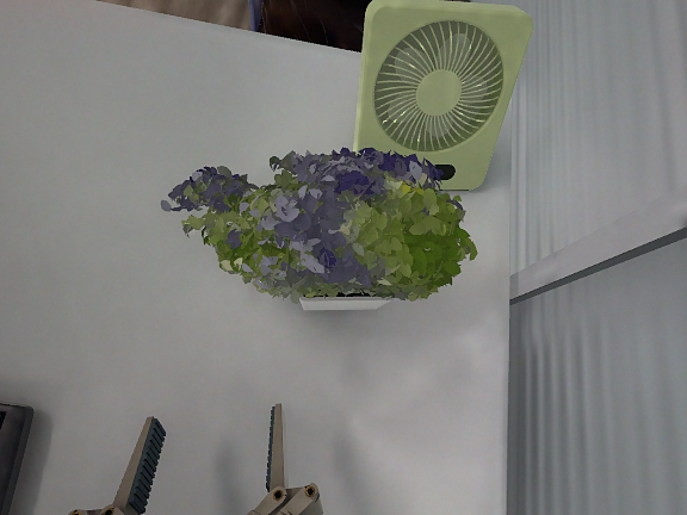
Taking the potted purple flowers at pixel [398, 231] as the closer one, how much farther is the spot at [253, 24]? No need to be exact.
roughly 71 cm

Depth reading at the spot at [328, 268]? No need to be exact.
roughly 26 cm

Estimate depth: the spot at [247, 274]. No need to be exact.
roughly 31 cm

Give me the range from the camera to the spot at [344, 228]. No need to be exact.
roughly 27 cm

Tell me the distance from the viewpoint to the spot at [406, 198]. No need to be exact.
roughly 27 cm

